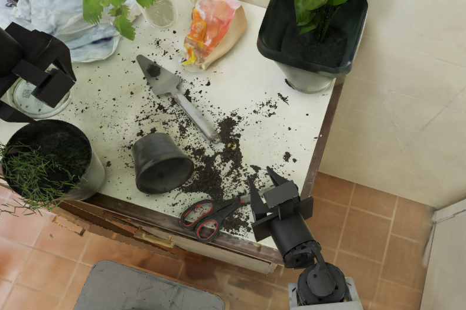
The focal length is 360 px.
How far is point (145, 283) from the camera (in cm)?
127.2
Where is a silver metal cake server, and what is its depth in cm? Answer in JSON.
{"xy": [170, 80], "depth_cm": 73.7}
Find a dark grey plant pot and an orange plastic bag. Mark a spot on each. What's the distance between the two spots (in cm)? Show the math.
Dark grey plant pot: pixel (69, 157), depth ≈ 59.4 cm
Orange plastic bag: pixel (202, 38), depth ≈ 69.3 cm
Offset in the image plane ≈ 31.1 cm
Depth offset = 69.3 - 59.4 = 9.9 cm
Distance = sqrt(offset in the image plane^2 + depth offset^2) = sqrt(31.1^2 + 9.9^2) = 32.6 cm
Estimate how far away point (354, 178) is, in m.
1.619
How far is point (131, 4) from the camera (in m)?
0.731
